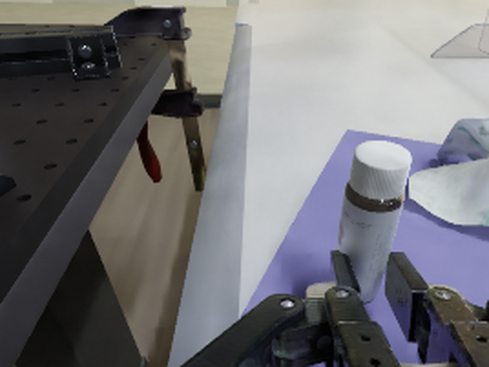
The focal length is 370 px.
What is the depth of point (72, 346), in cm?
28.9
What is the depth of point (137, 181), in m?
1.58
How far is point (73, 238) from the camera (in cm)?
20.3
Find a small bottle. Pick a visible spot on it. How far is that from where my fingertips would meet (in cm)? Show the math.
Where the fingertips would meet: at (368, 272), depth ≈ 16.9 cm
Small bottle: at (384, 178), depth ≈ 13.1 cm
Forward = object depth - fingertip depth = 13.1 - 16.9 = -3.8 cm
Right of the fingertips ≈ -0.1 cm
Down from the fingertips ≈ -3.8 cm
Distance = √(forward² + right² + down²) = √((-3.8)² + (-0.1)² + (-3.8)²) = 5.4 cm
